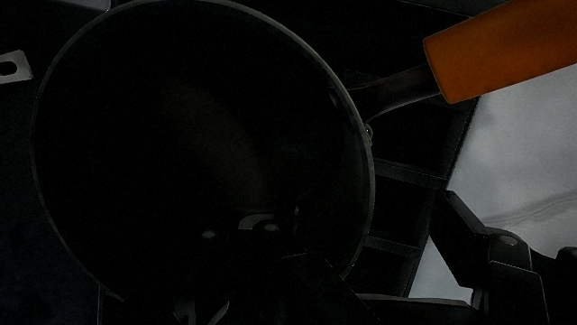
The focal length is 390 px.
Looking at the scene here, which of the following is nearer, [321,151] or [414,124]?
[321,151]

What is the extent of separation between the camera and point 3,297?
38.4cm

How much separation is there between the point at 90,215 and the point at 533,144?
0.32 metres

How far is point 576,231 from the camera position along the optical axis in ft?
1.04

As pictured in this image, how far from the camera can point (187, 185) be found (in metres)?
0.31

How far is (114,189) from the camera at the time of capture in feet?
0.81

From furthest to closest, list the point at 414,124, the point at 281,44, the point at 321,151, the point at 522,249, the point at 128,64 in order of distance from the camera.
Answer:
the point at 414,124 → the point at 321,151 → the point at 281,44 → the point at 128,64 → the point at 522,249

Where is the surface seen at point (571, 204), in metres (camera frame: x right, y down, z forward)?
(0.228, 0.034, 0.311)

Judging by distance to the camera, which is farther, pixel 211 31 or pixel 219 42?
pixel 219 42

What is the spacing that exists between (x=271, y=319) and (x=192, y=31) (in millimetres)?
177

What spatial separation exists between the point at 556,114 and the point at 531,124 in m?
0.02

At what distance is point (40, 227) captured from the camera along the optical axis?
35.2 cm

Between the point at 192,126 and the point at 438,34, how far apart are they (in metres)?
0.20

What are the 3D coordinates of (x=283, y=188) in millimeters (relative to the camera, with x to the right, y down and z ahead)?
(-2, 10, 154)

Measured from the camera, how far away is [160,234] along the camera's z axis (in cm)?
26.1

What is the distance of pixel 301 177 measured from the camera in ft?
0.98

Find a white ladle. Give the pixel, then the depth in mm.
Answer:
(13, 57), 299 mm

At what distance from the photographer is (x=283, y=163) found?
296 mm
